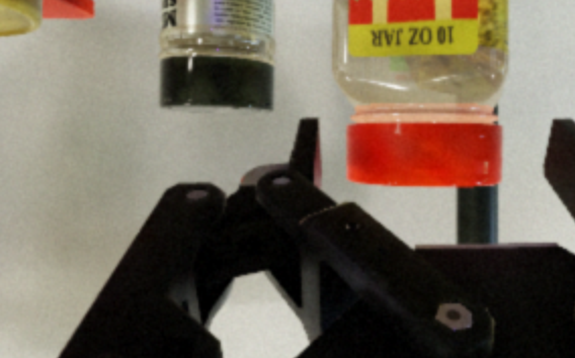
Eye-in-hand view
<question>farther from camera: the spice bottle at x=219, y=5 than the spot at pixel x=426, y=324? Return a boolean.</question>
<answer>True</answer>
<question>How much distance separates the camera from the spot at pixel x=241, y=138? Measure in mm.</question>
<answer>461mm.</answer>
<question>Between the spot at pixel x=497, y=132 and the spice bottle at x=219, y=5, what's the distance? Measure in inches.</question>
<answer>5.5in.</answer>
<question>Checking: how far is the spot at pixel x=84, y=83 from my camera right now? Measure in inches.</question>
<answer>17.5in.</answer>
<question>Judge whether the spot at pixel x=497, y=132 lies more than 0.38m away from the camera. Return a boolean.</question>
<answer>False</answer>
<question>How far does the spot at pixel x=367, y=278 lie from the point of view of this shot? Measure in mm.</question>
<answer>83mm.</answer>
